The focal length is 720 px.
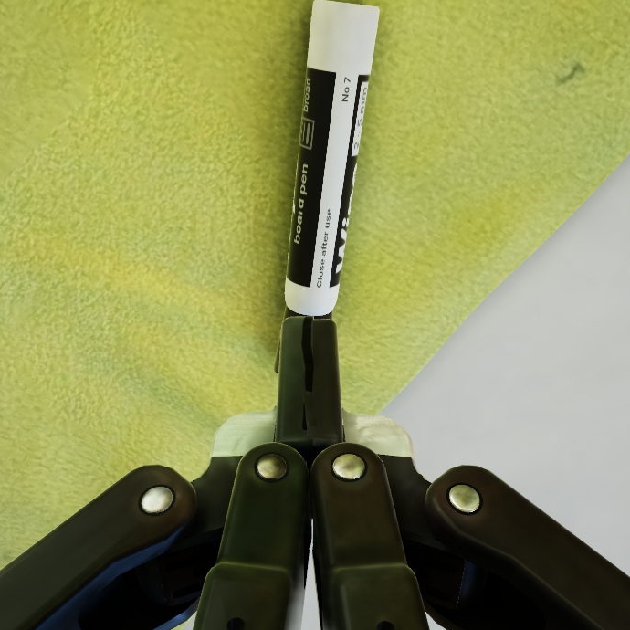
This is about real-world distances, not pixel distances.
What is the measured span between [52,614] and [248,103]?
156 mm

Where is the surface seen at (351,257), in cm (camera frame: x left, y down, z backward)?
(-1.2, -1.9, -23.7)

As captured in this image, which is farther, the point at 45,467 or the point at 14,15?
the point at 45,467

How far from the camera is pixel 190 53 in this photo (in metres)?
0.206

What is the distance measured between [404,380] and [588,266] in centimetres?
7.5

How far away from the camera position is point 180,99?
0.693ft

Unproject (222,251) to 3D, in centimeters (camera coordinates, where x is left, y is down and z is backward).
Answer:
(3.0, -2.0, -23.1)

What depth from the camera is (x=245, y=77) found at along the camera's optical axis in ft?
0.688

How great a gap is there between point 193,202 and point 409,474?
13.0 centimetres

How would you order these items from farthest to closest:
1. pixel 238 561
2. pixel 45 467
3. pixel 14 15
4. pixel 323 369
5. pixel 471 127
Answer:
1. pixel 45 467
2. pixel 471 127
3. pixel 14 15
4. pixel 323 369
5. pixel 238 561

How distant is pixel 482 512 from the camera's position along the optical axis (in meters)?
0.110

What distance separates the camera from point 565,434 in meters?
0.278

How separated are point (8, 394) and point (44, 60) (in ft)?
0.370

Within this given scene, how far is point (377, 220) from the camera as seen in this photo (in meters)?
0.233

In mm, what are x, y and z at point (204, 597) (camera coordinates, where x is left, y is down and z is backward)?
(15, 38, -96)

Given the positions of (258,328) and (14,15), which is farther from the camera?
(258,328)

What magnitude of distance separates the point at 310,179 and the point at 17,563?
0.445ft

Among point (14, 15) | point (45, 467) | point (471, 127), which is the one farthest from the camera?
point (45, 467)

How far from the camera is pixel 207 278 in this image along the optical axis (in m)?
0.234

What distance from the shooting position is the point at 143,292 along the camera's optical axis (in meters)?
0.233

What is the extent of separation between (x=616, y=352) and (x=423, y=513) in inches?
6.96

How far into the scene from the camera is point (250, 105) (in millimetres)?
213
